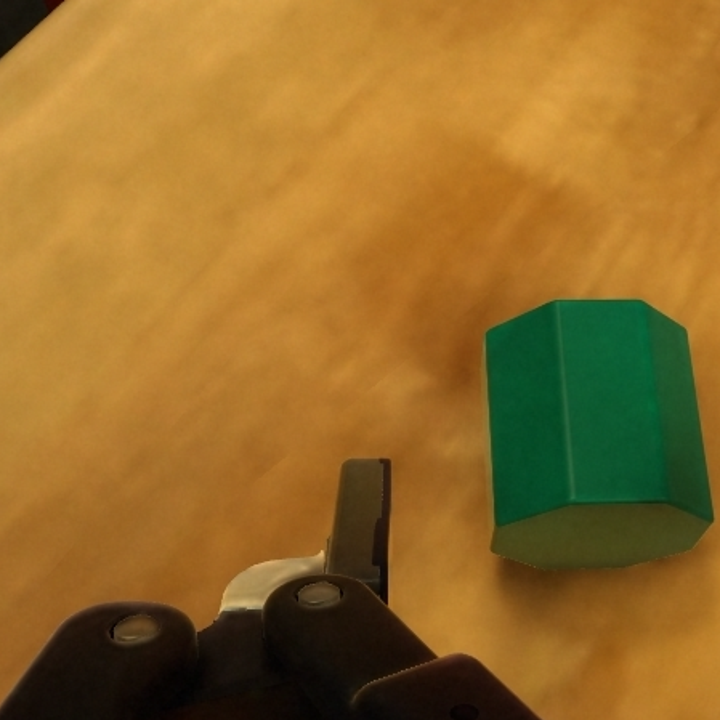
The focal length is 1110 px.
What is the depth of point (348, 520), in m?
0.139
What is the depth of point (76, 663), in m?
0.105
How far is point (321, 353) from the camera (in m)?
0.228
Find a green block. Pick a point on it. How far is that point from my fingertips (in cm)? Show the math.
Where the fingertips would meet: at (595, 498), depth ~ 17.0 cm
Green block: at (595, 404), depth ~ 18.3 cm
Ahead = object depth - fingertip depth = 18.3 - 17.0 = 1.3 cm
Right of the fingertips ~ 0.2 cm
Down from the fingertips ~ -1.4 cm
Distance = sqrt(ahead**2 + right**2 + down**2) = sqrt(1.3**2 + 0.2**2 + (-1.4)**2) = 1.9 cm
